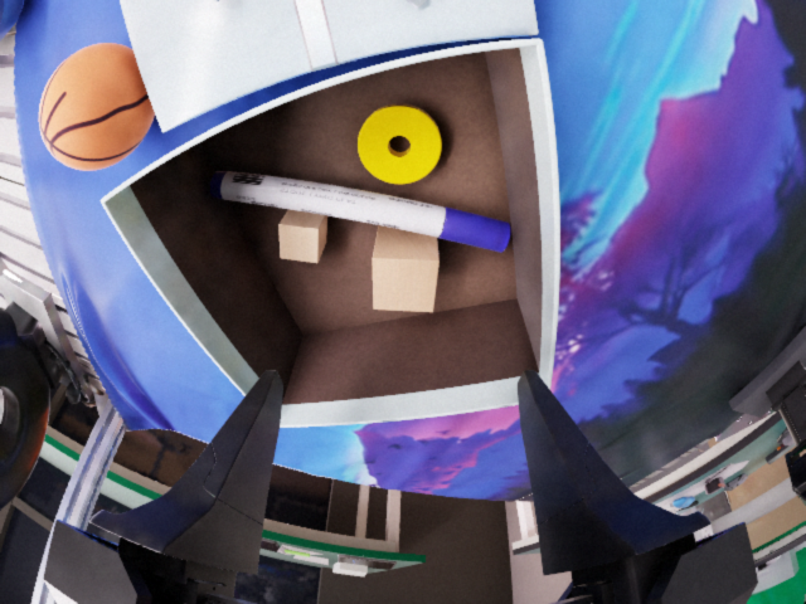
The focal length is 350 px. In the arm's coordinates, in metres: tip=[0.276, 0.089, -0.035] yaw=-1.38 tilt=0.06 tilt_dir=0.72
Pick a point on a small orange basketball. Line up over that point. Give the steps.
Small orange basketball: at (95, 93)
Going straight down, the gripper lands at: (404, 286)
Gap right in the picture ≈ -0.118 m
Gap up in the picture ≈ 0.107 m
Picture right, in the arm's axes = (cos(yaw), sin(yaw)) = (cos(-1.38), sin(-1.38)) = (0.190, -0.982)
Picture up, in the arm's axes = (-sin(yaw), cos(yaw)) = (0.982, 0.190)
Move = gap right × picture right + gap up × picture up = -0.118 × (0.190, -0.982) + 0.107 × (0.982, 0.190) = (0.083, 0.136) m
New position = tip + move = (0.276, 0.089) + (0.083, 0.136) = (0.359, 0.225) m
Length of the move = √(0.083² + 0.136²) = 0.159 m
Lined up before moving (within 0.02 m)? 0.159 ≥ 0.02, so no
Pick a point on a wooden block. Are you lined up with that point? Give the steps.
Wooden block: at (408, 273)
Going straight down, the gripper lands at: (404, 286)
Gap right in the picture ≈ 0.001 m
Gap up in the picture ≈ 0.007 m
Picture right, in the arm's axes = (cos(yaw), sin(yaw)) = (cos(-1.38), sin(-1.38)) = (0.190, -0.982)
Picture up, in the arm's axes = (-sin(yaw), cos(yaw)) = (0.982, 0.190)
Move = gap right × picture right + gap up × picture up = 0.001 × (0.190, -0.982) + 0.007 × (0.982, 0.190) = (0.007, 0.000) m
New position = tip + move = (0.276, 0.089) + (0.007, 0.000) = (0.283, 0.089) m
Length of the move = √(0.007² + 0.000²) = 0.007 m
Lined up (within 0.02 m)? 0.007 < 0.02, so yes
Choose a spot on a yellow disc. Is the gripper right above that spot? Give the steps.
Yellow disc: at (382, 155)
Going straight down, the gripper lands at: (404, 286)
Gap right in the picture ≈ -0.011 m
Gap up in the picture ≈ 0.054 m
Picture right, in the arm's axes = (cos(yaw), sin(yaw)) = (cos(-1.38), sin(-1.38)) = (0.190, -0.982)
Picture up, in the arm's axes = (-sin(yaw), cos(yaw)) = (0.982, 0.190)
Move = gap right × picture right + gap up × picture up = -0.011 × (0.190, -0.982) + 0.054 × (0.982, 0.190) = (0.051, 0.021) m
New position = tip + move = (0.276, 0.089) + (0.051, 0.021) = (0.327, 0.110) m
Length of the move = √(0.051² + 0.021²) = 0.055 m
Lined up (within 0.02 m)? 0.055 ≥ 0.02, so no
